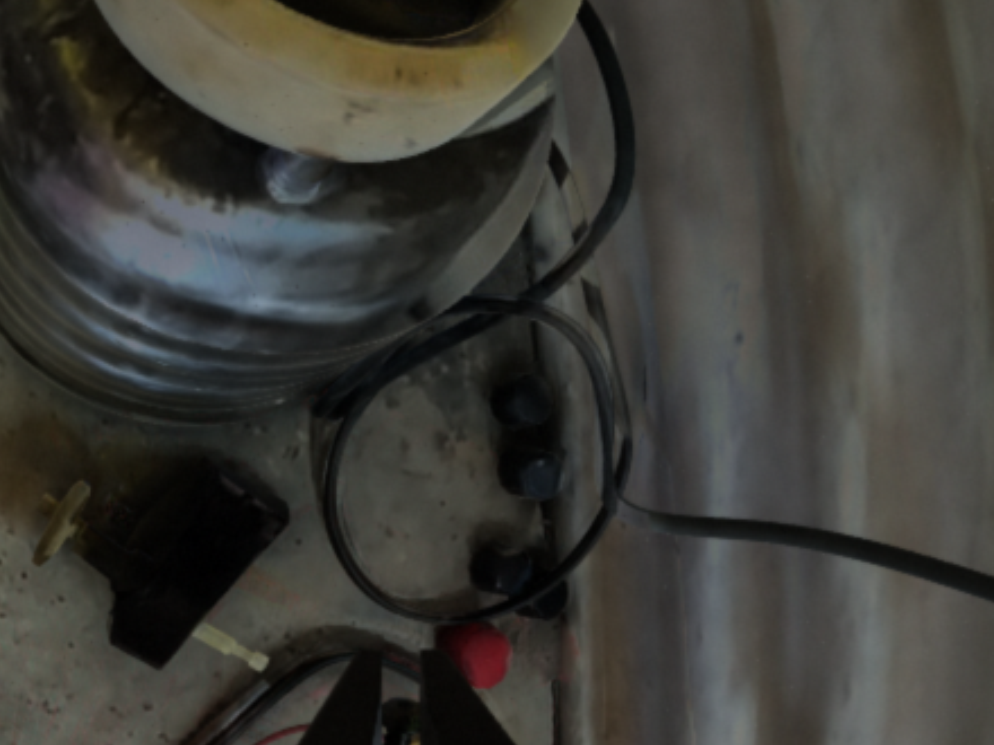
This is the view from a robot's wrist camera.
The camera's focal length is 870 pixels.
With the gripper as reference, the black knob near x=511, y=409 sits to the right.
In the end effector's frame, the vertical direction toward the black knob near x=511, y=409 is down.
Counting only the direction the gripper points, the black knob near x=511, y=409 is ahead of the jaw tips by 22.5 centimetres.
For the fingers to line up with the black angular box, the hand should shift 6.6 centimetres left.
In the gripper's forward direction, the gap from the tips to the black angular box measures 13.1 centimetres.
